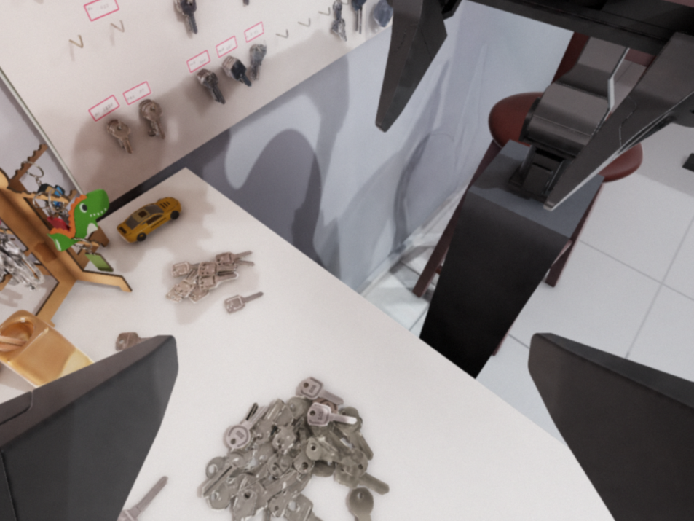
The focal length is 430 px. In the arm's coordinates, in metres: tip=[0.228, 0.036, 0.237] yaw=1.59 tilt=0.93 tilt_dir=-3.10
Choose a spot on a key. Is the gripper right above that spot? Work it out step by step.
Key: at (223, 497)
Where the gripper would land: (341, 517)
Gap right in the picture ≈ -0.101 m
Gap up in the picture ≈ 0.015 m
Picture right, in the arm's axes = (cos(yaw), sin(yaw)) = (cos(1.59), sin(1.59)) = (-0.019, 1.000)
Picture up, in the arm's axes = (-sin(yaw), cos(yaw)) = (-1.000, -0.019)
Move = gap right × picture right + gap up × picture up = -0.101 × (-0.019, 1.000) + 0.015 × (-1.000, -0.019) = (-0.013, -0.101) m
New position = tip + move = (0.228, 0.036) + (-0.013, -0.101) = (0.215, -0.065) m
Length of the move = √((-0.013)² + (-0.101)²) = 0.102 m
Lined up (within 0.02 m)? 0.102 ≥ 0.02, so no
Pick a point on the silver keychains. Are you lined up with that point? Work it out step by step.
Silver keychains: at (11, 256)
Where the gripper would land: (341, 517)
Gap right in the picture ≈ -0.305 m
Gap up in the picture ≈ 0.199 m
Picture right, in the arm's axes = (cos(yaw), sin(yaw)) = (cos(1.59), sin(1.59)) = (-0.019, 1.000)
Picture up, in the arm's axes = (-sin(yaw), cos(yaw)) = (-1.000, -0.019)
Move = gap right × picture right + gap up × picture up = -0.305 × (-0.019, 1.000) + 0.199 × (-1.000, -0.019) = (-0.193, -0.309) m
New position = tip + move = (0.228, 0.036) + (-0.193, -0.309) = (0.035, -0.273) m
Length of the move = √((-0.193)² + (-0.309)²) = 0.364 m
Lined up (within 0.02 m)? 0.364 ≥ 0.02, so no
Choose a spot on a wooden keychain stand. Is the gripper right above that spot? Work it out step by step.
Wooden keychain stand: at (9, 200)
Where the gripper would land: (341, 517)
Gap right in the picture ≈ -0.303 m
Gap up in the picture ≈ 0.237 m
Picture right, in the arm's axes = (cos(yaw), sin(yaw)) = (cos(1.59), sin(1.59)) = (-0.019, 1.000)
Picture up, in the arm's axes = (-sin(yaw), cos(yaw)) = (-1.000, -0.019)
Move = gap right × picture right + gap up × picture up = -0.303 × (-0.019, 1.000) + 0.237 × (-1.000, -0.019) = (-0.231, -0.308) m
New position = tip + move = (0.228, 0.036) + (-0.231, -0.308) = (-0.003, -0.272) m
Length of the move = √((-0.231)² + (-0.308)²) = 0.385 m
Lined up (within 0.02 m)? 0.385 ≥ 0.02, so no
